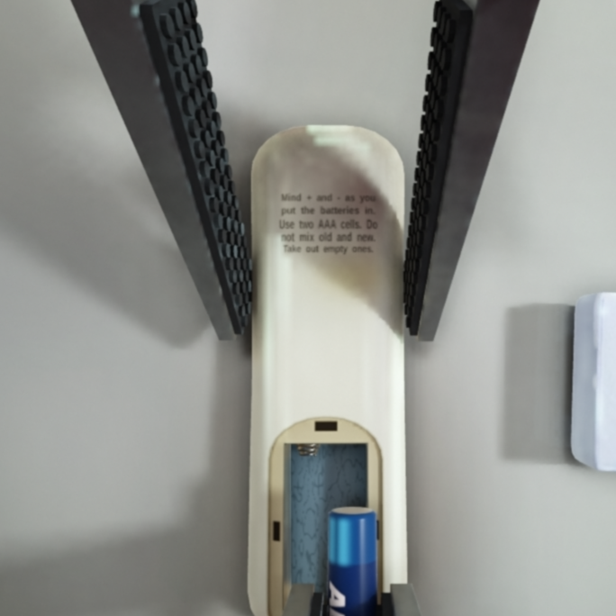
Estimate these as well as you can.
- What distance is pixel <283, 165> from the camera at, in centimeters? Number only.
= 11.7
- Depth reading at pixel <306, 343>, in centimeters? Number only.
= 11.3
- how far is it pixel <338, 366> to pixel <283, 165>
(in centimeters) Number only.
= 5.7
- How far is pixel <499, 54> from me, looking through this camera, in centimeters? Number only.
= 6.3
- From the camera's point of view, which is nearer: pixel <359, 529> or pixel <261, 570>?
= pixel <359, 529>
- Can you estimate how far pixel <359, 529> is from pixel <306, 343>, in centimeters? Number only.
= 4.8
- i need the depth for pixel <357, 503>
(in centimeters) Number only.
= 12.0
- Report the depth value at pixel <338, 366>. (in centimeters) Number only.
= 11.1
